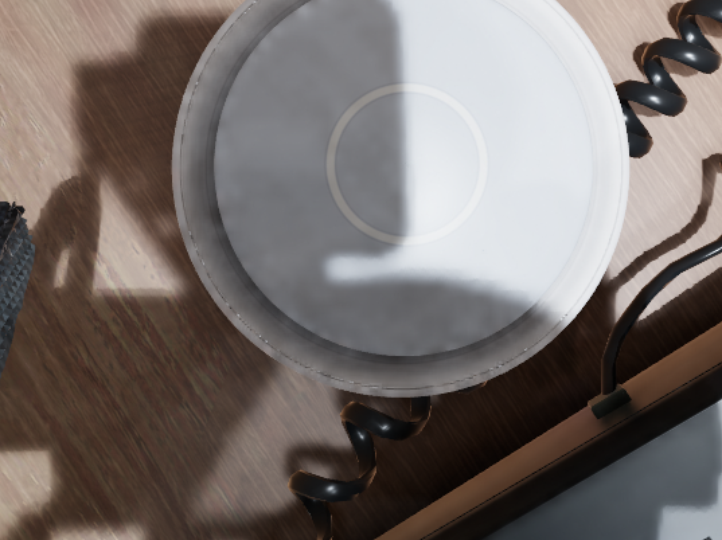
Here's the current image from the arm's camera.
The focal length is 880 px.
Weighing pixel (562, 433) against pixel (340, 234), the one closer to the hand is pixel (340, 234).
